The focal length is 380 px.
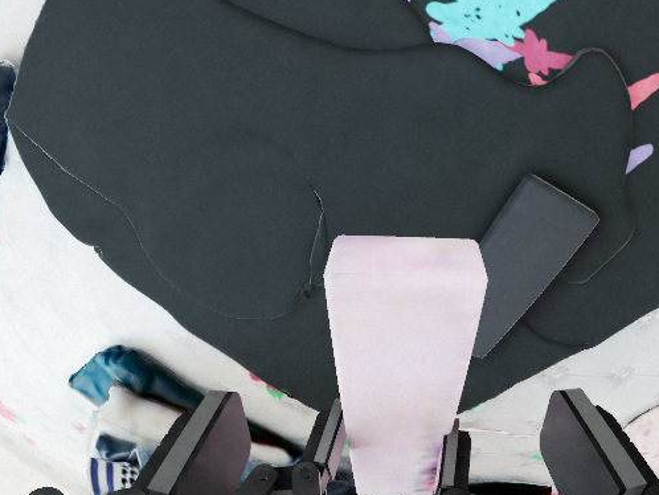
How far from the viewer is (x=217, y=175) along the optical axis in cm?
25.4

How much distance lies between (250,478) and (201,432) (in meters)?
0.09

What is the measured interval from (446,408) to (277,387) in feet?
0.95

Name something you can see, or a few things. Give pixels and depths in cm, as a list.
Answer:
- cream garment [147, 421]: 40.1 cm
- long pink box [416, 384]: 13.4 cm
- dark rectangular block [528, 248]: 24.4 cm

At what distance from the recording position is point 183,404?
451mm

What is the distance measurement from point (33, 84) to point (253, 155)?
0.21 metres

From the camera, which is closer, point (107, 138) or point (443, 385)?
point (443, 385)

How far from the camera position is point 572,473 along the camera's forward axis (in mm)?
62

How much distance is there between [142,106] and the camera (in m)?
0.24

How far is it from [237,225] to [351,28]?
0.16 metres

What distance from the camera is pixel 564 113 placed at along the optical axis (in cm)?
19.6

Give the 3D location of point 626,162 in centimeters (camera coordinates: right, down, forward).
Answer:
(20.4, -6.4, 20.4)

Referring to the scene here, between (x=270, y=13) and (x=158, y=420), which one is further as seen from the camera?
(x=158, y=420)

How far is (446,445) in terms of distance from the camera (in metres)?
0.15

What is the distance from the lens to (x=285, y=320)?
0.33 meters

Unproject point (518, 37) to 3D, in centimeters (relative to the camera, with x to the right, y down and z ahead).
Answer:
(10.5, -12.6, 18.0)

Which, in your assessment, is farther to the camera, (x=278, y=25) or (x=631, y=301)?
(x=631, y=301)

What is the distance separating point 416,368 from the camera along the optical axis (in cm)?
12.9
